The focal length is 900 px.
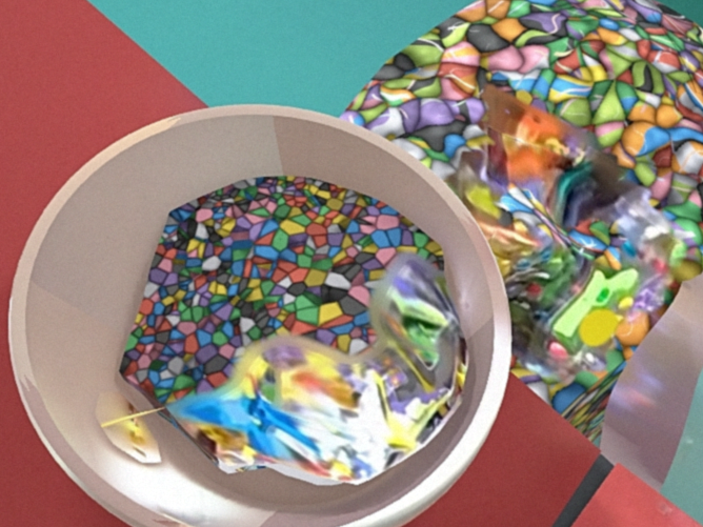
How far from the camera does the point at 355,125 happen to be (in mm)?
808

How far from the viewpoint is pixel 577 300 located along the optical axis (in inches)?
41.60

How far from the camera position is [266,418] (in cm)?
72.1

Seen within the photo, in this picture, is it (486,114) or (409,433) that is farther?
(486,114)

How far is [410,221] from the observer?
0.807 meters

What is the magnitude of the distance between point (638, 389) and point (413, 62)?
536 mm

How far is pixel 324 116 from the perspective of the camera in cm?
81.3

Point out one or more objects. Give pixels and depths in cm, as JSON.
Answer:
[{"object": "pinkish-grey sheet", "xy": [662, 361], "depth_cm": 98.2}, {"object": "multicoloured mosaic-patterned container", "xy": [626, 85], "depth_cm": 117.1}, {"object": "colourful packet", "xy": [244, 408], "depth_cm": 72.2}, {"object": "off-white tub", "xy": [105, 285], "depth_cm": 79.1}]

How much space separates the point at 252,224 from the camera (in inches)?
31.86

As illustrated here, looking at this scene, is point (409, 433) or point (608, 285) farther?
point (608, 285)

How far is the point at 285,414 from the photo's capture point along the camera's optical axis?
2.354 feet

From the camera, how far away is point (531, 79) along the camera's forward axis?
3.930 feet

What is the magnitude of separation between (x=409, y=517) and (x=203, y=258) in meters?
0.300

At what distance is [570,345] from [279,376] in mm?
429

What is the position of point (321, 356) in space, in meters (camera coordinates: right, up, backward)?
(-0.024, -0.073, -0.719)

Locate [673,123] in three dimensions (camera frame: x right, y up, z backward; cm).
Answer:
(42.4, 18.5, -116.9)

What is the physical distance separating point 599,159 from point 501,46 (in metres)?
0.208
